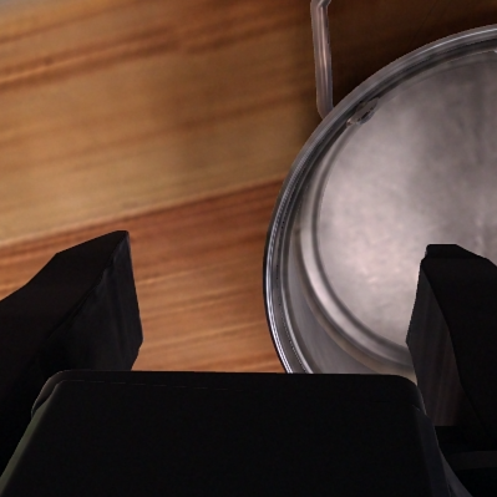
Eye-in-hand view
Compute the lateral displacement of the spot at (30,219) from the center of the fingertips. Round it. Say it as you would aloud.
Left by six centimetres
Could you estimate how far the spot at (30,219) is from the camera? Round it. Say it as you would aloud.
Fourteen centimetres
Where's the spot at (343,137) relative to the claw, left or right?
Right
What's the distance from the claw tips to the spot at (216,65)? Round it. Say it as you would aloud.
Five centimetres
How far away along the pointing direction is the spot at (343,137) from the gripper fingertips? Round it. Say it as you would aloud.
Three centimetres
